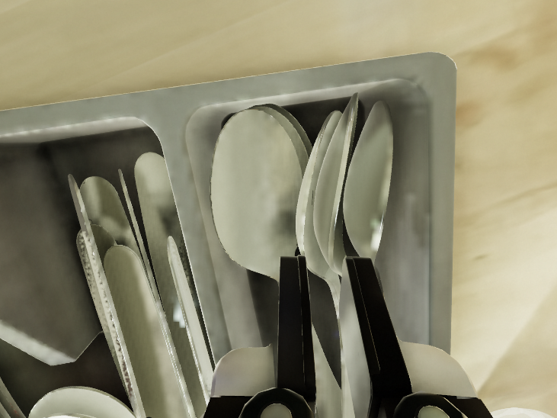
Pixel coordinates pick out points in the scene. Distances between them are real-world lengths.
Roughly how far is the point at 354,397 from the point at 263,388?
0.03m

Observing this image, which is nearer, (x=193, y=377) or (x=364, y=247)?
(x=364, y=247)

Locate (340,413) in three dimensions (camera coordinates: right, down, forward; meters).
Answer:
(0.029, 0.095, 0.166)

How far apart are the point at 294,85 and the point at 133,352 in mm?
118

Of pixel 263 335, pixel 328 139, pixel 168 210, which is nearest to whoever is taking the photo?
pixel 328 139

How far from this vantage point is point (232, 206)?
0.11 metres

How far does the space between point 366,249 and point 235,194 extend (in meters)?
0.05

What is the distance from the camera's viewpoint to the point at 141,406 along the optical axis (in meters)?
0.13

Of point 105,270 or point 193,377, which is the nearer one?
point 105,270

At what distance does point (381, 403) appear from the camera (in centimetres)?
6.3

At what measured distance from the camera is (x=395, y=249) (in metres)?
0.12

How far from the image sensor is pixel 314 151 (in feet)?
0.32

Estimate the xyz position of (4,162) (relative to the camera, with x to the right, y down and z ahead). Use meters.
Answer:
(-0.084, -0.014, 0.111)

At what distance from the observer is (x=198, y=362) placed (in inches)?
5.18

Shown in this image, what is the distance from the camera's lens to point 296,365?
66 millimetres

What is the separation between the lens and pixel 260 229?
0.12 metres

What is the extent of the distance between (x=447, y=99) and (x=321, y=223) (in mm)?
45
